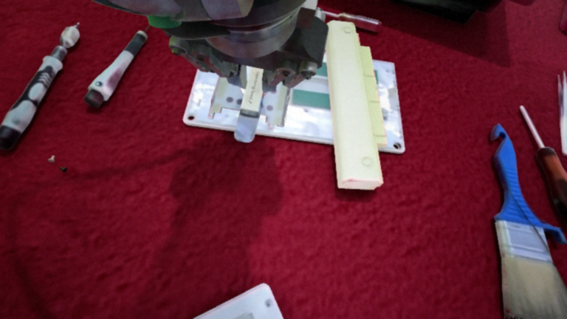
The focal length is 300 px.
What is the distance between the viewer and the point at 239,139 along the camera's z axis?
26.1cm

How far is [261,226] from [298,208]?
0.116 feet

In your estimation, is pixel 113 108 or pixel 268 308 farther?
pixel 113 108

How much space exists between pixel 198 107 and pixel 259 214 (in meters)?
0.119

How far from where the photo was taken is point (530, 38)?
1.367ft

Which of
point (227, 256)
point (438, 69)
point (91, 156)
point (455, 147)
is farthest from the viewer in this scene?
point (438, 69)

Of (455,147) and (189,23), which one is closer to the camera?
(189,23)

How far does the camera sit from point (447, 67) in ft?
1.203

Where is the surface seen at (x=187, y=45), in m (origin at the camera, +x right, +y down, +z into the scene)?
(-0.056, -0.066, 0.174)

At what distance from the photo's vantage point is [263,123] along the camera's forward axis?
288 millimetres

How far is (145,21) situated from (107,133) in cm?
14.8

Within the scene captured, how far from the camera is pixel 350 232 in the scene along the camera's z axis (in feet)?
0.835

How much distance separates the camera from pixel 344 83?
11.77 inches

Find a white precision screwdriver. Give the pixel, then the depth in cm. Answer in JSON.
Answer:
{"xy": [100, 91], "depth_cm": 27.0}

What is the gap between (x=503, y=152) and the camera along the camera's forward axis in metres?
0.304

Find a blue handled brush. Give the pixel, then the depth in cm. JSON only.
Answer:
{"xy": [535, 293], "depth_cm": 23.8}

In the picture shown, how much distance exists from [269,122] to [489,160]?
23.1 centimetres

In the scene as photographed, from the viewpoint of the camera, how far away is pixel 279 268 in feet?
0.767

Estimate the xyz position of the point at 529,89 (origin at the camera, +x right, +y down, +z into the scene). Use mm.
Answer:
(303, -86, 368)

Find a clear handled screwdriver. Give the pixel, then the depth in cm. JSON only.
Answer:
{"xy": [363, 21], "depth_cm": 36.8}

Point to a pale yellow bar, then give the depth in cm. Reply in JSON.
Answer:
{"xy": [368, 124], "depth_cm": 27.9}
